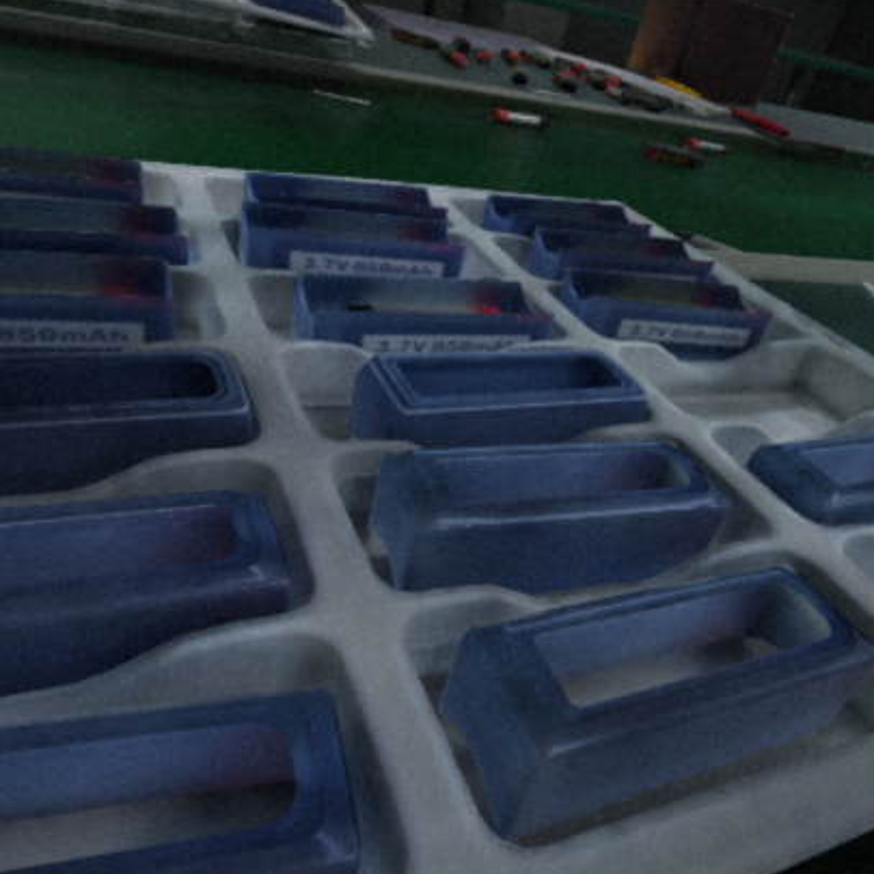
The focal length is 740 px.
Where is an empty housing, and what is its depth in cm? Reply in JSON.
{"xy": [516, 726], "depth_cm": 11.2}
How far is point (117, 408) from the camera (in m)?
0.151
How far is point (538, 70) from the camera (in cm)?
99.5
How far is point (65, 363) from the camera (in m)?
0.162
